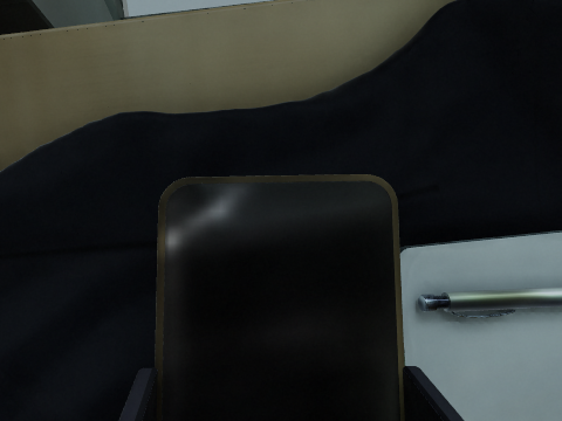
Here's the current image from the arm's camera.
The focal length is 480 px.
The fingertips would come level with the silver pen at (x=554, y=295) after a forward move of 7.5 centimeters.
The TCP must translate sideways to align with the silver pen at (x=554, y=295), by 14.3 centimeters right.
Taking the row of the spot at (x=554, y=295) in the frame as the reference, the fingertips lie below it.
